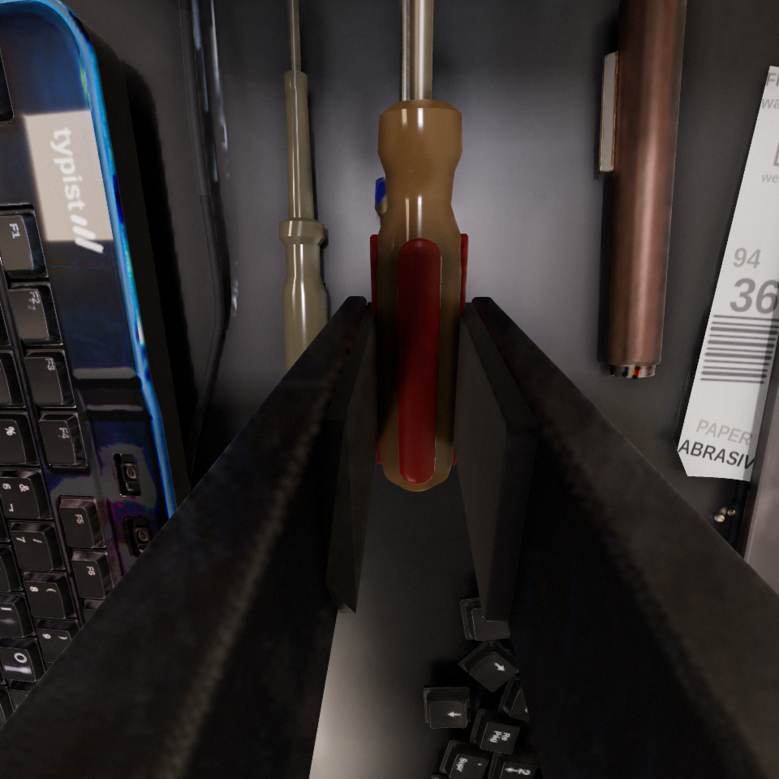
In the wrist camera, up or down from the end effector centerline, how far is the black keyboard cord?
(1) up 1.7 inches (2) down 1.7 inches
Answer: 1
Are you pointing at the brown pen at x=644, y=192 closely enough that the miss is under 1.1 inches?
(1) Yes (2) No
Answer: 2
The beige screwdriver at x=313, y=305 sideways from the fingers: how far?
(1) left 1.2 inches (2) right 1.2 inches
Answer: 1
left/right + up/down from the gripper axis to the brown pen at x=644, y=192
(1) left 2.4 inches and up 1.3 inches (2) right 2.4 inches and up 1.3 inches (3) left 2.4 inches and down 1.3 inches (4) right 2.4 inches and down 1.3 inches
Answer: 2
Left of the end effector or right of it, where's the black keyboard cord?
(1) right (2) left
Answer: 2
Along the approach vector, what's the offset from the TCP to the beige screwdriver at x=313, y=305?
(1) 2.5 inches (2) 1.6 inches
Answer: 2
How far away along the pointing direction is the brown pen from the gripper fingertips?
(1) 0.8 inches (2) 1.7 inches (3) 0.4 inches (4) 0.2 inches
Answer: 2
